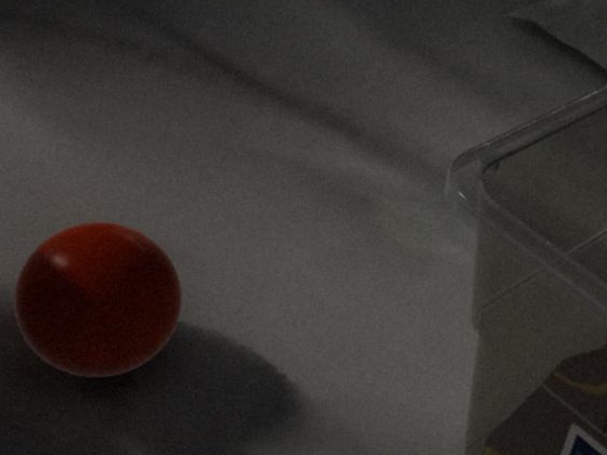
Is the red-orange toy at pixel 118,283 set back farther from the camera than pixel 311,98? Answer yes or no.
No.

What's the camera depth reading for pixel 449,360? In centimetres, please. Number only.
39.4

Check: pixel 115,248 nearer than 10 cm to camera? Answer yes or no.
No.

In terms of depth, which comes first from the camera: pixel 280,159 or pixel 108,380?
pixel 108,380

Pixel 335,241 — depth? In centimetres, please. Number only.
43.7

